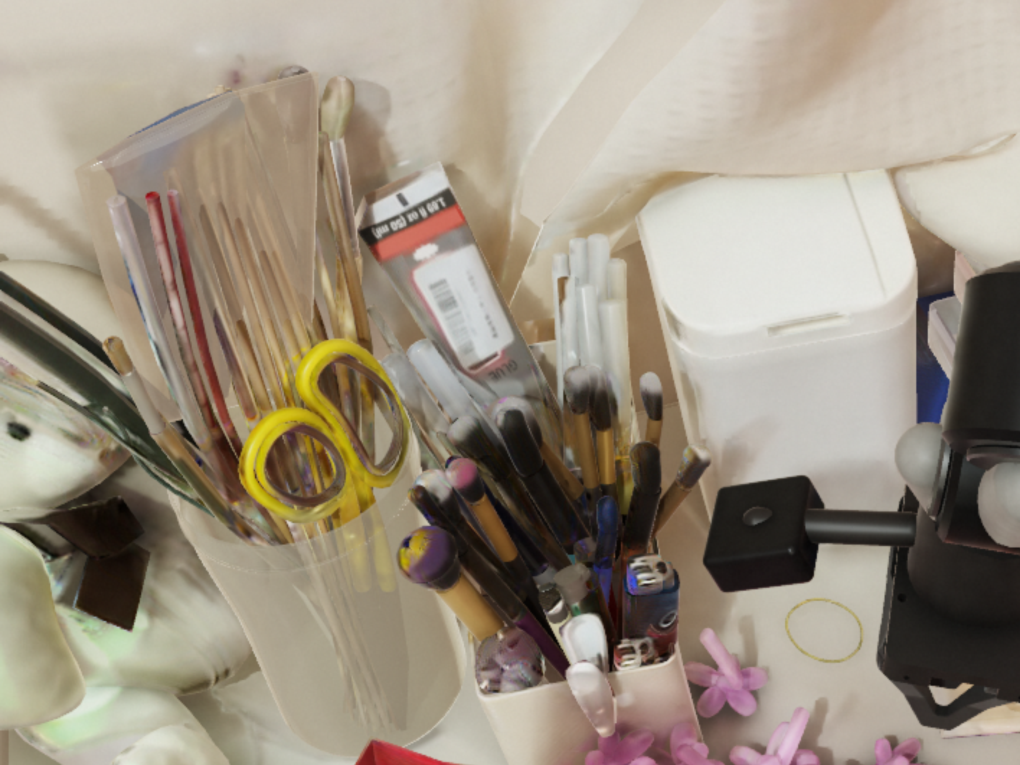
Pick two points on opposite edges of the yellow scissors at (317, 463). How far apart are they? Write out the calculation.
Actual size ≈ 7.7 cm
Edge pixels: (279, 517), (384, 369)
Size in the image = √((384 − 279)² + (517 − 369)²) = 181 px
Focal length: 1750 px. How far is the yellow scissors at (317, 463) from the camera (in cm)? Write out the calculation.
Depth = focal length × actual size ÷ size in the image = 1750 × 7.7 ÷ 181 = 74.4 cm
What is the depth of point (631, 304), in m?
0.941
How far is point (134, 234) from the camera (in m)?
0.648
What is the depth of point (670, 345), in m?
0.841
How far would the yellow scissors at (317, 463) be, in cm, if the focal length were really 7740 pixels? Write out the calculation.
Depth = focal length × actual size ÷ size in the image = 7740 × 7.7 ÷ 181 = 329.3 cm
